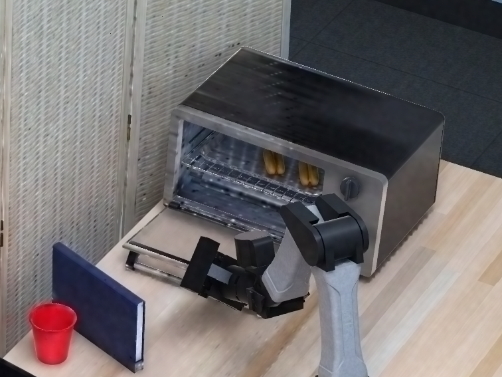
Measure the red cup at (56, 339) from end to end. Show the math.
True size: about 10.0 cm
Edges: (49, 303), (61, 362)
Apparent size = sqrt((61 - 49)^2 + (362 - 303)^2) = 60 px
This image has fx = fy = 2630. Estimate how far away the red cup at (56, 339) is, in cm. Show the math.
Depth = focal length * true size / apparent size = 2630 * 10.0 / 60 = 438.3 cm
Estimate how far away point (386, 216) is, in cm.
456.7
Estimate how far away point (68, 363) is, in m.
4.375
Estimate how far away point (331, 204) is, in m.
4.071
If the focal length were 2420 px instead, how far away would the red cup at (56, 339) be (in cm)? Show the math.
Depth = focal length * true size / apparent size = 2420 * 10.0 / 60 = 403.3 cm
